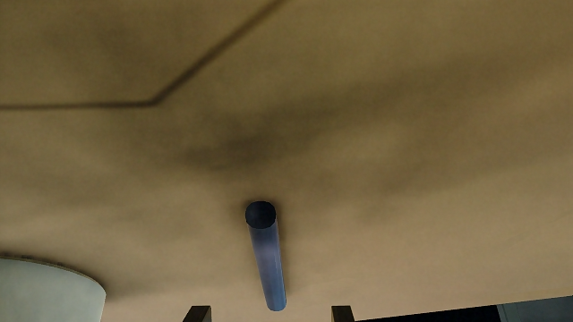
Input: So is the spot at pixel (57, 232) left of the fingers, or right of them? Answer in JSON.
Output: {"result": "left"}
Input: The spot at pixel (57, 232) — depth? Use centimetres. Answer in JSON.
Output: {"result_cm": 17.8}
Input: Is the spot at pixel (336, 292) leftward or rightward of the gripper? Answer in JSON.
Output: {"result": "right"}
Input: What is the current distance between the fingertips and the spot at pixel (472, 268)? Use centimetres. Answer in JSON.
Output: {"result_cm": 11.7}
